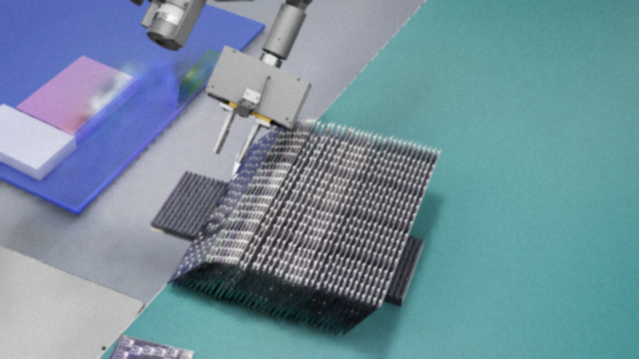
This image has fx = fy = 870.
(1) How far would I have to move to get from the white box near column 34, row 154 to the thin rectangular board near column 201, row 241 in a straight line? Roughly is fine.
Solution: 4 ft
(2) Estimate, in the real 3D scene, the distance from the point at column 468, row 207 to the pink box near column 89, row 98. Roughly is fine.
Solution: 5 ft
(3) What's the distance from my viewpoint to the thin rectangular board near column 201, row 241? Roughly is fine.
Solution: 5 ft
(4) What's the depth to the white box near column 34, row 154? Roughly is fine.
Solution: 9 ft
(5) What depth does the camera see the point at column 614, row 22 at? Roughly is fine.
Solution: 7 ft
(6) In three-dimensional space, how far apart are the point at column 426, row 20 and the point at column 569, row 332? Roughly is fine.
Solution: 3 ft
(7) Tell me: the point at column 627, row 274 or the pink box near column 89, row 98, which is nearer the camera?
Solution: the point at column 627, row 274
